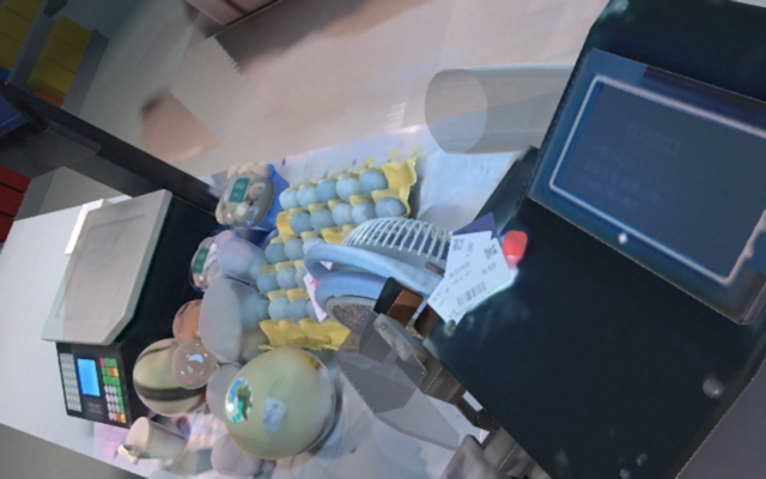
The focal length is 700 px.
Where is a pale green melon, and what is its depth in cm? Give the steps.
Location: (256, 408)
Endpoints: (238, 446), (321, 362)
Size in pixels = sqrt((321 - 238)**2 + (446 - 362)**2) = 118 px
Real size ~ 15.5 cm
Depth = focal length * real size / size in pixels = 700 * 15.5 / 118 = 91.9 cm
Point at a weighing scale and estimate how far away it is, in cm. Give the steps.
Location: (115, 255)
Endpoints: (79, 343), (135, 197)
Size in pixels = sqrt((135 - 79)**2 + (343 - 197)**2) = 156 px
Real size ~ 29.7 cm
Depth = focal length * real size / size in pixels = 700 * 29.7 / 156 = 133.3 cm
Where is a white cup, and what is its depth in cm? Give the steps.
Location: (164, 440)
Endpoints: (128, 434), (176, 458)
Size in pixels = sqrt((176 - 128)**2 + (458 - 434)**2) = 54 px
Real size ~ 9.2 cm
Depth = focal length * real size / size in pixels = 700 * 9.2 / 54 = 119.3 cm
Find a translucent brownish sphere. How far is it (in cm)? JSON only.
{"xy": [186, 369], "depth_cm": 108.0}
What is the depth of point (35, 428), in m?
1.692
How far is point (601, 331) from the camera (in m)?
0.337
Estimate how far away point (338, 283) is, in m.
0.731
